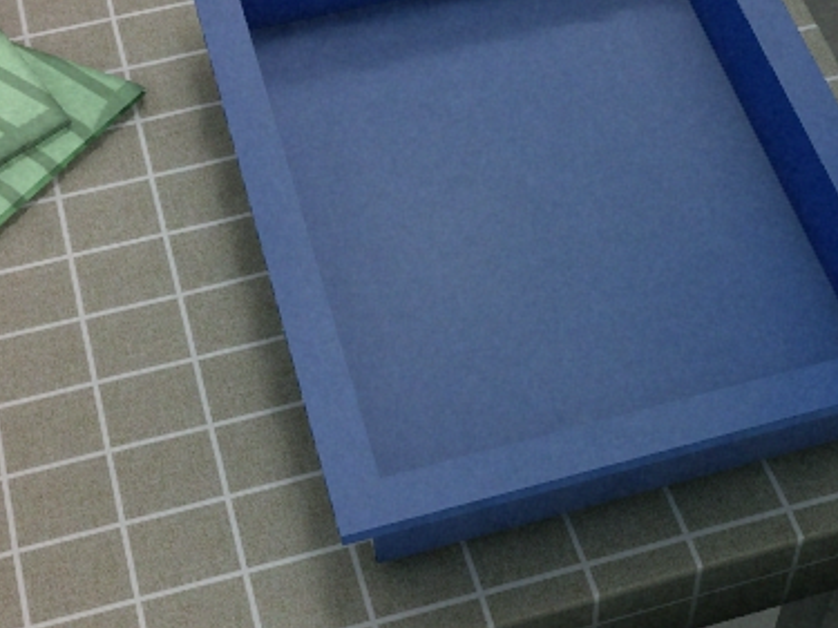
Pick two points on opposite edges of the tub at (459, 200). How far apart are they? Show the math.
Actual span: about 28.4 cm
Edge pixels: (263, 254), (835, 98)
Apparent span = sqrt((835 - 263)^2 + (254 - 98)^2) = 593 px
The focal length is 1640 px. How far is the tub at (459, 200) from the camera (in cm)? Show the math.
Distance = focal length * actual span / apparent span = 1640 * 28.4 / 593 = 78.5 cm
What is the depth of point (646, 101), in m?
0.867
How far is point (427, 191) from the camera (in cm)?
83.3
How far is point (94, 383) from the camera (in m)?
0.775
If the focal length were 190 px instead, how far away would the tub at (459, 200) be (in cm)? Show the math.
Distance = focal length * actual span / apparent span = 190 * 28.4 / 593 = 9.1 cm
